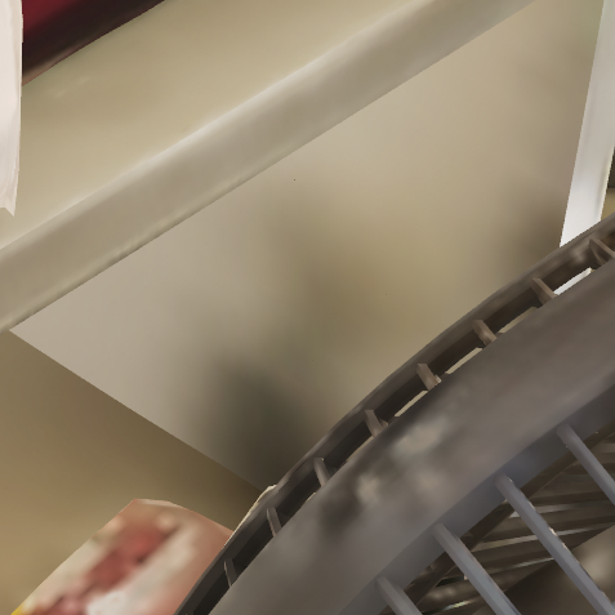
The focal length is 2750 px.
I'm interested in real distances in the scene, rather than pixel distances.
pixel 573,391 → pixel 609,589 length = 3.9 cm
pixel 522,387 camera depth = 47.8 cm
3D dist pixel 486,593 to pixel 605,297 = 5.8 cm
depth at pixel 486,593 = 46.5 cm
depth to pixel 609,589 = 48.6 cm
